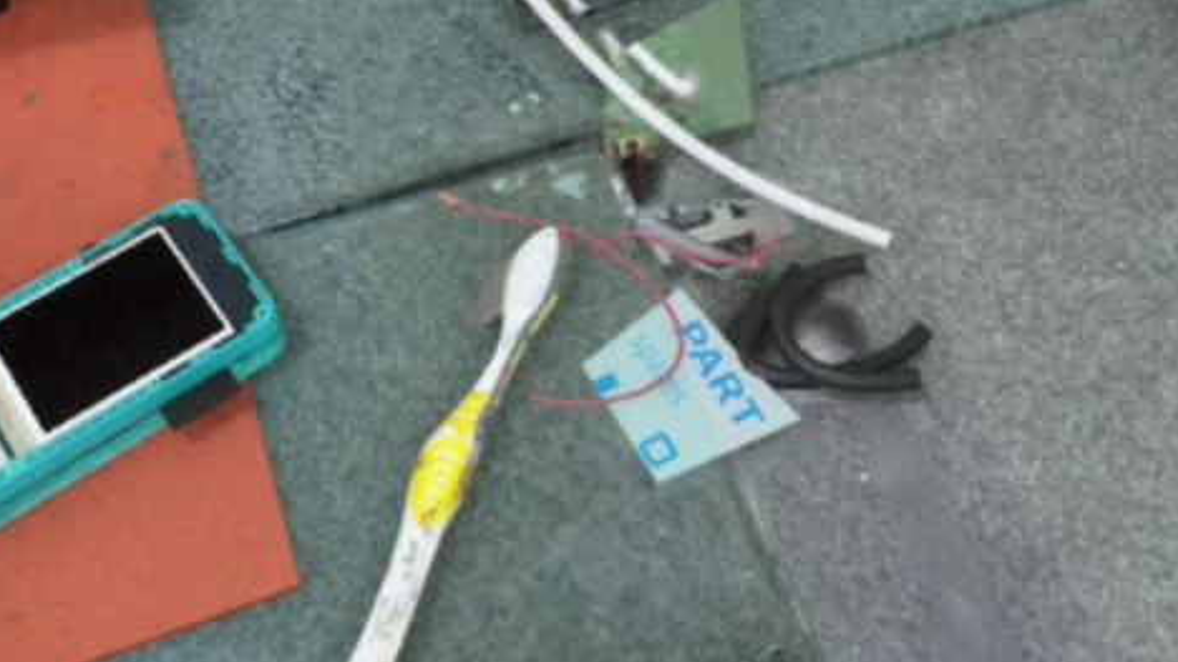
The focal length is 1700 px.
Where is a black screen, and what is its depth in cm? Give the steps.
Pixel: (132, 331)
Edges: (7, 388), (196, 277)
Size in pixels = √((196 − 7)² + (388 − 277)²) = 219 px
Physical size ≈ 5.3 cm
Distance = focal length × physical size / size in pixels = 1700 × 5.3 / 219 = 41.1 cm
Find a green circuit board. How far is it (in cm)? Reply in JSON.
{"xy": [680, 66], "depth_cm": 49.2}
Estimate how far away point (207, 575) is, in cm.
40.5
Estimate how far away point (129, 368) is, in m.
0.42
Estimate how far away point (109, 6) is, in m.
0.52
